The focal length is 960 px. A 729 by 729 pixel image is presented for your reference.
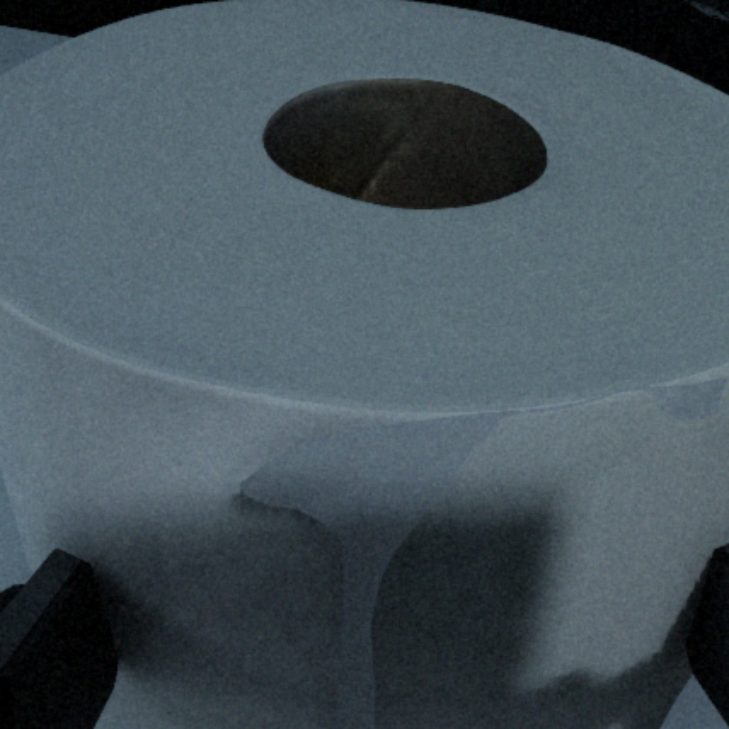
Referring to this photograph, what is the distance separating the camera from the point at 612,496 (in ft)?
0.378

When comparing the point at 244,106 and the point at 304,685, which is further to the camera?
the point at 244,106

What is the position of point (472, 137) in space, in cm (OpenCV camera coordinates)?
(2.0, -4.1, 17.1)

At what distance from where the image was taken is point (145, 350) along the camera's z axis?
109mm

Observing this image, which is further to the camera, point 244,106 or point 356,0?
point 356,0

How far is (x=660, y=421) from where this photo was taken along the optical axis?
0.111m

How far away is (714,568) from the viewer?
5.14 inches

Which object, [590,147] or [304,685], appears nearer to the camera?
[304,685]

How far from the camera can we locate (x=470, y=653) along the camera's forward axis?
126mm

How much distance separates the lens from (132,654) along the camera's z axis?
14.5 centimetres

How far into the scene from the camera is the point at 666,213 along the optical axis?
0.450 ft

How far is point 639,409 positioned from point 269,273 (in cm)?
4.8

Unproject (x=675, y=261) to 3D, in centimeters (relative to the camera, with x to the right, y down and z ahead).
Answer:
(4.2, -1.4, 12.8)

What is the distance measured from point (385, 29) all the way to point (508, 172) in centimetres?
4.1

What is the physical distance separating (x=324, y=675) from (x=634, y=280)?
0.066 m

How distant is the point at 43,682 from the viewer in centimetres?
11.9

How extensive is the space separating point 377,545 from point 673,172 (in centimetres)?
7.7
